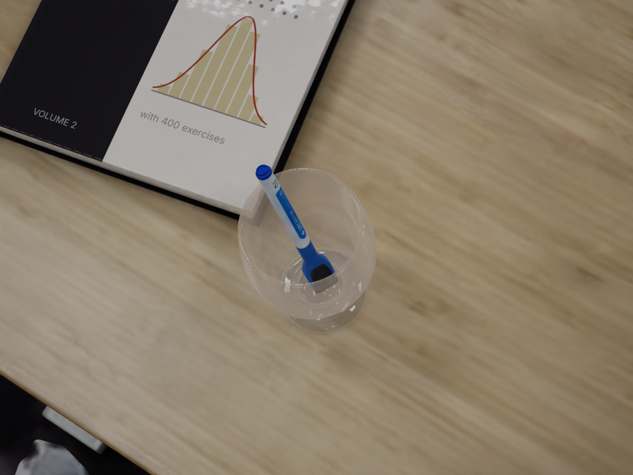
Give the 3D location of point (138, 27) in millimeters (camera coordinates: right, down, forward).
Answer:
(-129, -152, 1132)

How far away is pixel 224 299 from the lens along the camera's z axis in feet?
3.572

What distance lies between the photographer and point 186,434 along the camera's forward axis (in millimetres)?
1060

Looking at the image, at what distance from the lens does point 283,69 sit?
1.108 metres

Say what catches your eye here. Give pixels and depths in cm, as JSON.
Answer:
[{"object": "blue marker", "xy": [289, 220], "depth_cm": 98.0}]

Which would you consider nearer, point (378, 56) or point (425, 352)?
point (425, 352)

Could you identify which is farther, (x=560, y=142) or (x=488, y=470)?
(x=560, y=142)

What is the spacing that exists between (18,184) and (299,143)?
0.207 metres

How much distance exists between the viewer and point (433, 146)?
110.9 cm

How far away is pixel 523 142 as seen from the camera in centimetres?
110.3

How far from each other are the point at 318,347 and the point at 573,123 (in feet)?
0.790

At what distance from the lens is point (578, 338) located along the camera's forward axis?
105.4 cm

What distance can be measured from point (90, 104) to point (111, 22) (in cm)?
6.6

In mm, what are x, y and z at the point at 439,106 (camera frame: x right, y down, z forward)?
(88, -94, 1119)

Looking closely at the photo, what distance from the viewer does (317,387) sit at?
1062 mm

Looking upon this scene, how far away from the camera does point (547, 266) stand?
1072mm

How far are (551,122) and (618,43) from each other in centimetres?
7.8
